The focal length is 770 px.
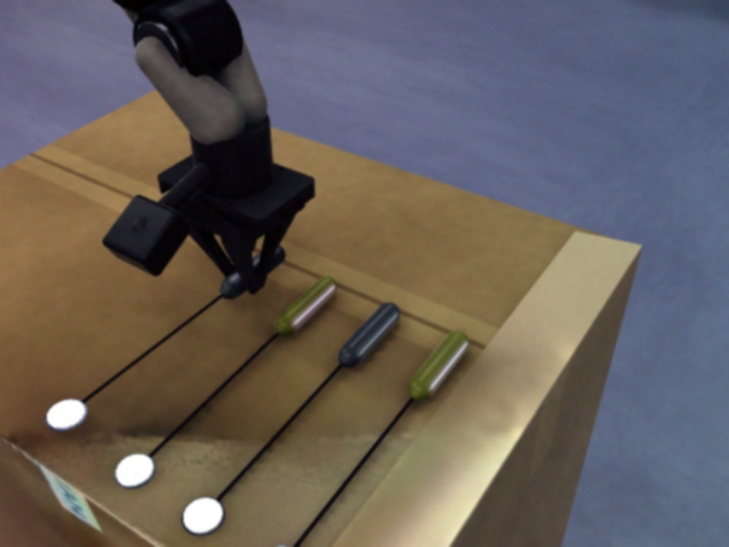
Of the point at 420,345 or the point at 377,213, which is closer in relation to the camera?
the point at 420,345

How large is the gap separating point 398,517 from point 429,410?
3.59 inches

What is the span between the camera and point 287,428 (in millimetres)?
524

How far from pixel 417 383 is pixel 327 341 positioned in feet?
0.29

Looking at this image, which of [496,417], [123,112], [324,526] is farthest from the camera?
[123,112]

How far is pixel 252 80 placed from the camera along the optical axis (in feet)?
1.71

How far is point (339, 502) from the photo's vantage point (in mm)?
479

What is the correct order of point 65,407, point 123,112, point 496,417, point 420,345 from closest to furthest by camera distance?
point 65,407 → point 496,417 → point 420,345 → point 123,112

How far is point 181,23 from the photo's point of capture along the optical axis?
1.553ft

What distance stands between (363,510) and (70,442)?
206 millimetres

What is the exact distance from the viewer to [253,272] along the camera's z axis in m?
0.59

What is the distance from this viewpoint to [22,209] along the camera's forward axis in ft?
2.41

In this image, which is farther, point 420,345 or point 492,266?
point 492,266

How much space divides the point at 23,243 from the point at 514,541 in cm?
50.8

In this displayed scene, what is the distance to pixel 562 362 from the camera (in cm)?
56.9

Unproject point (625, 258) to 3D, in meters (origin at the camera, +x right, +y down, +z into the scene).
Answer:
(0.222, -0.012, 0.667)

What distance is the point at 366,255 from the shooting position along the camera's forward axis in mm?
678

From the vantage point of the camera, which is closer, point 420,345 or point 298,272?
point 420,345

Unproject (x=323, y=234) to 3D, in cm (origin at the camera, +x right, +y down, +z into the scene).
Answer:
(-3.8, -3.5, 70.2)

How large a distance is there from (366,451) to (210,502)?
0.11 meters

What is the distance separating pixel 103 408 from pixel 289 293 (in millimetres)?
177

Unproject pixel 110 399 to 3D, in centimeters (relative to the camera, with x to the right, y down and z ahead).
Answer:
(-18.2, 9.0, 54.4)

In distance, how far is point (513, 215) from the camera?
726 millimetres
